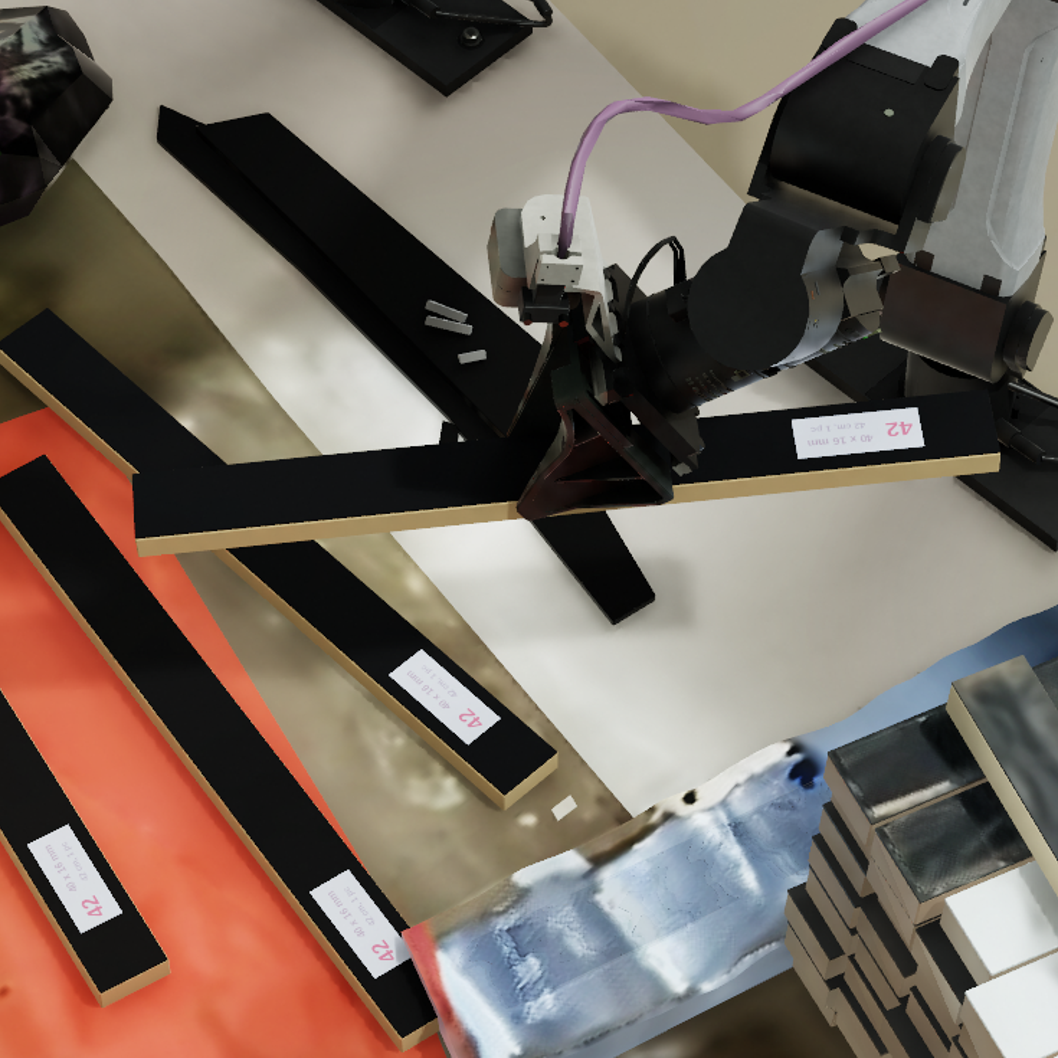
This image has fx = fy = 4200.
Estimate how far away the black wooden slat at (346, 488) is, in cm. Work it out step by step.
Physical span: about 4.2 cm
Opposite edges: (343, 453), (351, 535)
Apparent span = sqrt((351 - 343)^2 + (535 - 453)^2) = 82 px
Distance = focal length * physical span / apparent span = 4200 * 4.2 / 82 = 215.1 cm
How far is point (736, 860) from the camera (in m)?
2.166
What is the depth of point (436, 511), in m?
2.035
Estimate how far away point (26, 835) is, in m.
2.194
